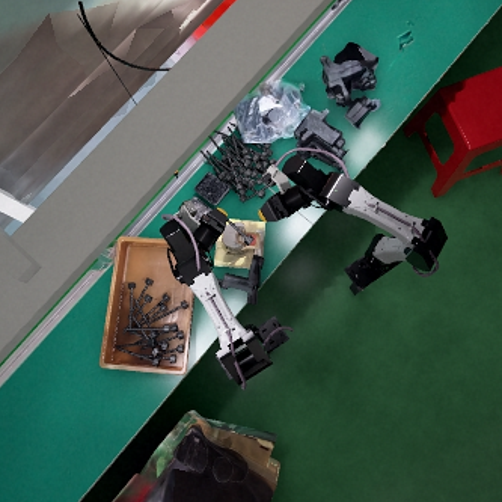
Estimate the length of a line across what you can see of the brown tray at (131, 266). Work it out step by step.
Physical size ≈ 38.9 cm
Opposite edges: (142, 372), (157, 238)
Apparent size = √((157 - 142)² + (372 - 238)²) = 135 px
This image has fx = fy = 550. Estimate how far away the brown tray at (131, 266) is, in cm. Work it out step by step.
Depth = focal length × physical size / apparent size = 550 × 38.9 / 135 = 158.5 cm
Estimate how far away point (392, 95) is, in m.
1.803
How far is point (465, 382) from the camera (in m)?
2.222
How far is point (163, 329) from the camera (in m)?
1.608
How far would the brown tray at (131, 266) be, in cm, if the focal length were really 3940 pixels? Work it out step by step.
Depth = focal length × physical size / apparent size = 3940 × 38.9 / 135 = 1135.3 cm
